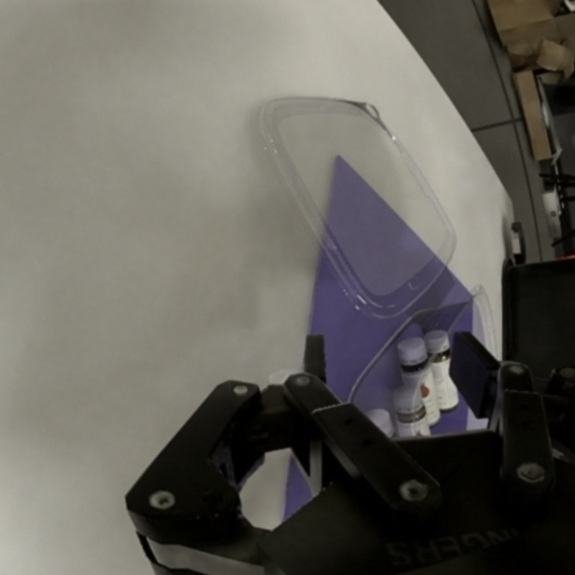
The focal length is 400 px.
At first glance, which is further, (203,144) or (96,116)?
(203,144)

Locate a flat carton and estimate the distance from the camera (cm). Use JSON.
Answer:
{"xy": [538, 131], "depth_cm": 111.0}

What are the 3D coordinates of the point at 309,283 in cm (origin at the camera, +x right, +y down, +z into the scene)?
(1.3, -0.2, 23.5)

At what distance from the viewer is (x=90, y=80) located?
13.4cm

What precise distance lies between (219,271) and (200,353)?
0.128 feet

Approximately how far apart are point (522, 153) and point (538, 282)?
832 millimetres

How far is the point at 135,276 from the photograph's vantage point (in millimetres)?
152

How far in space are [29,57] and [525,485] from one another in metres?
0.200

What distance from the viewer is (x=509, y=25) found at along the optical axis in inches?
37.86

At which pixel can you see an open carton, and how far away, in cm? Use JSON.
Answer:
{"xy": [554, 38], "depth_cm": 93.7}

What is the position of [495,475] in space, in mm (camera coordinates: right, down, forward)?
(45, 43, 74)

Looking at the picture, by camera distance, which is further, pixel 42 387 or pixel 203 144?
pixel 203 144

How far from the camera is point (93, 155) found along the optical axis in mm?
138

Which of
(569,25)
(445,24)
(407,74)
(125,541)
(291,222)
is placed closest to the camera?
(125,541)

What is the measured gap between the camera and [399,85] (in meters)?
0.373

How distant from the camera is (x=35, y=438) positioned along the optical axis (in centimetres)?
11.5

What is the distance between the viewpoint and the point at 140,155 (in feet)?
0.507

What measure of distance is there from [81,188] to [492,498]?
159mm

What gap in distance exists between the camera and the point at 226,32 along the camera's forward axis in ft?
0.629
